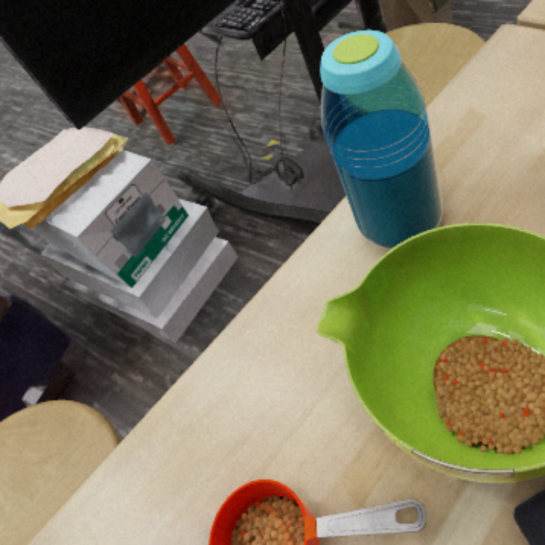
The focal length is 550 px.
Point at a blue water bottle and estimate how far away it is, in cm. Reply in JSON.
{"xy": [388, 184], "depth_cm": 47.8}
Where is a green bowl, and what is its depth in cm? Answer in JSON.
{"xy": [449, 352], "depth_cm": 45.9}
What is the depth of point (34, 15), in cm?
105.3
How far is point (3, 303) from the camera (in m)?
1.641
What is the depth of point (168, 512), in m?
0.446
